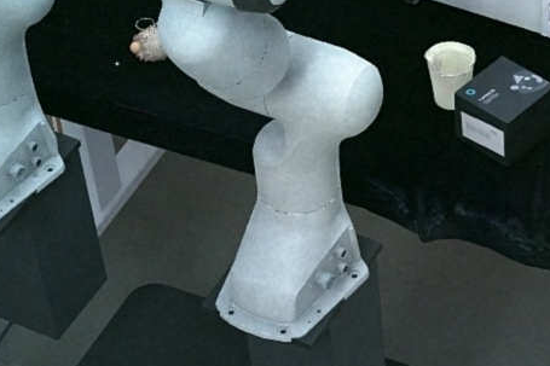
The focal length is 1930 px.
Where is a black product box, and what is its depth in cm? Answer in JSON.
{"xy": [516, 109], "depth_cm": 273.5}
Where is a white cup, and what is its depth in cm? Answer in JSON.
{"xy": [444, 74], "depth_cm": 289.1}
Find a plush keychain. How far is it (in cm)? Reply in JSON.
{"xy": [150, 40], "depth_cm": 295.1}
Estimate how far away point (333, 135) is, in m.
2.40
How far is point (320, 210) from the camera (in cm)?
253.6
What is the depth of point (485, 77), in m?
2.79
